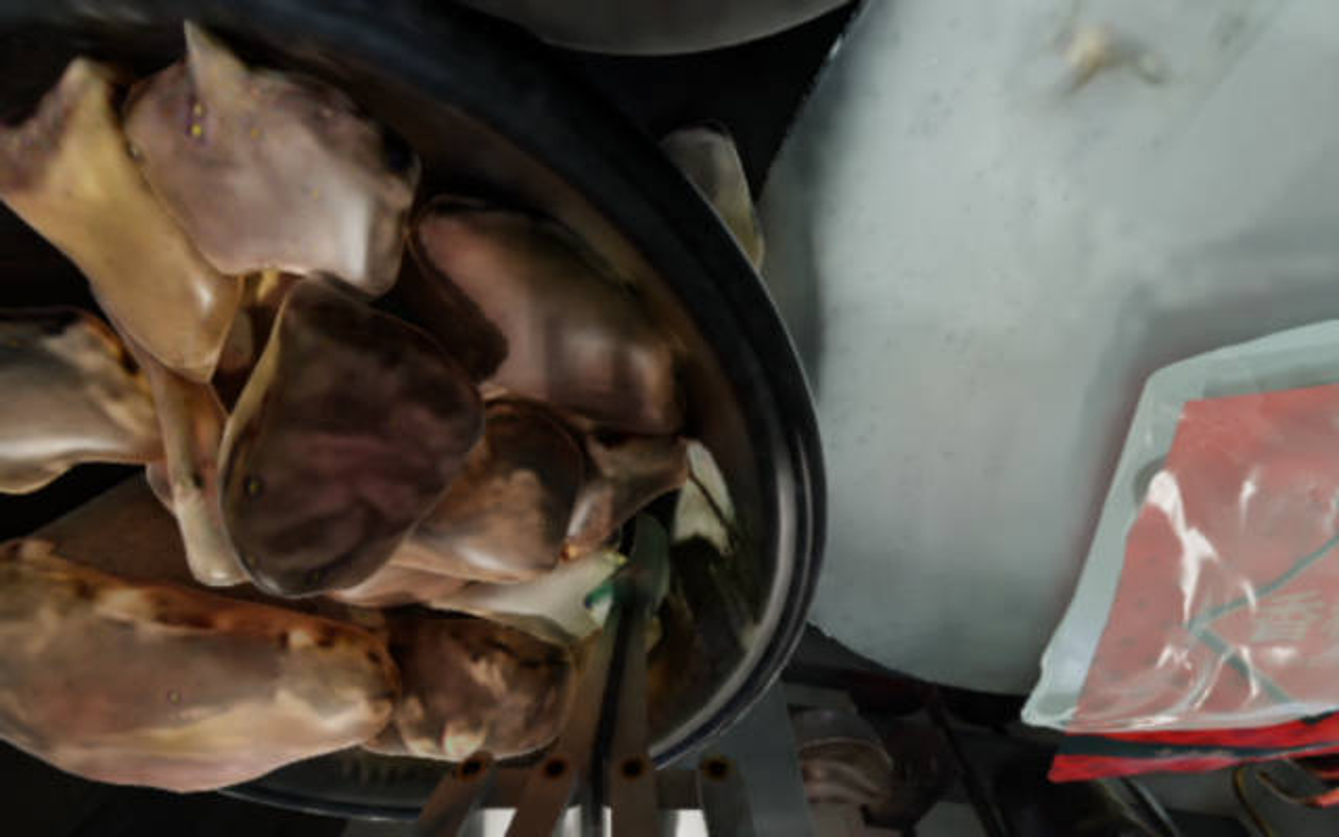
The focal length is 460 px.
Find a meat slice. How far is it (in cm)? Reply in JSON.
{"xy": [214, 126], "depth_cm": 8.7}
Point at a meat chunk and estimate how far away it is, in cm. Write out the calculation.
Location: (237, 681)
Opposite edges: (153, 786), (208, 594)
Span in the image = √((208 - 153)² + (786 - 594)²) = 200 px
Real span ≈ 6.1 cm
Depth = focal length × real span / span in the image = 460 × 6.1 / 200 = 14.0 cm
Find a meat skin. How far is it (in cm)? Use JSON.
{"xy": [53, 134], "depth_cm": 9.0}
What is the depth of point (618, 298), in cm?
12.7
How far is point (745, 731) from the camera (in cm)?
48.8
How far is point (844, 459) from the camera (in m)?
0.185
